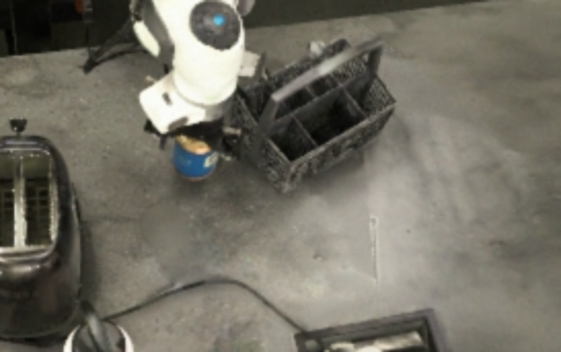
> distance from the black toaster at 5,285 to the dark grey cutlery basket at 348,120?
The vector from the black toaster at 5,285 to the dark grey cutlery basket at 348,120 has a length of 0.63 m.
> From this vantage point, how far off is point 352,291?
Looking through the camera, point 352,291 is about 1.72 m away.
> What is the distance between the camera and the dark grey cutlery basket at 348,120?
The distance between the lens and the dark grey cutlery basket at 348,120 is 1.80 m.
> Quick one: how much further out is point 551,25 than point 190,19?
How much farther point 551,25 is than point 190,19 from the camera: 0.63 m.
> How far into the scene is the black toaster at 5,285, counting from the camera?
Measured from the camera, the black toaster at 5,285 is 1.47 m away.
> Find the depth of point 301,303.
From the viewpoint of this photo, point 301,303 is 1.69 m away.
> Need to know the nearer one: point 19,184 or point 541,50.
From the camera's viewpoint, the closer of point 19,184 and point 541,50 is point 19,184.
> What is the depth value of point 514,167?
The estimated depth of point 514,167 from the camera is 1.86 m.
